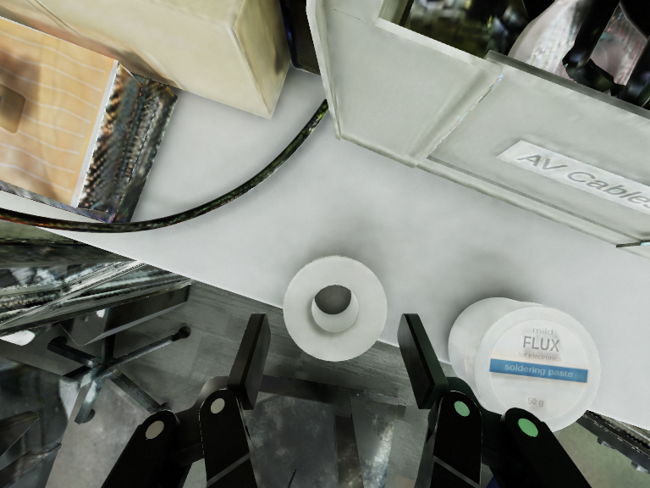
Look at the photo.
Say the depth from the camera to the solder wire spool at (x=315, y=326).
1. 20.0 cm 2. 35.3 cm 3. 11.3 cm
3
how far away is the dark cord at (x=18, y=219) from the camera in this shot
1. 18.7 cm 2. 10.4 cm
2
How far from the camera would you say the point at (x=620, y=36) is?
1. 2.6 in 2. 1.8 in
1
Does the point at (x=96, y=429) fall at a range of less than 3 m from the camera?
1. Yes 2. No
1
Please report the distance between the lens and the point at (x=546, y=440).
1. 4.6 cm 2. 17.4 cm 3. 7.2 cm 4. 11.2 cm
3
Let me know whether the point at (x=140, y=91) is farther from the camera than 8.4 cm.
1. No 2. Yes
2
